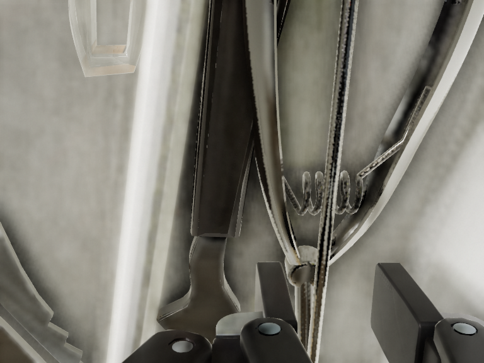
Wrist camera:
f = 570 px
1. Across and up/down, how far is the spot at pixel (94, 176) from where the TCP is pointing?
68 mm to the left and 34 mm up should do it.
2. Check whether the end effector's approach axis comes within 40 mm of the spot at pixel (115, 165). Return a boolean.
False
3. In the wrist cam view, is the spot at pixel (356, 83) up or down from where the gripper points, and by how much?
61 mm up in the wrist view.
4. With 20 mm more along my pointing direction, would I still be short of the spot at pixel (115, 165)? Return a boolean.
False
5. side-to-side offset of the spot at pixel (356, 83) from fingertips
8 mm to the right, roughly.
6. Give the along-axis distance from the fingertip plane to the spot at pixel (94, 176).
Roughly 12 mm.
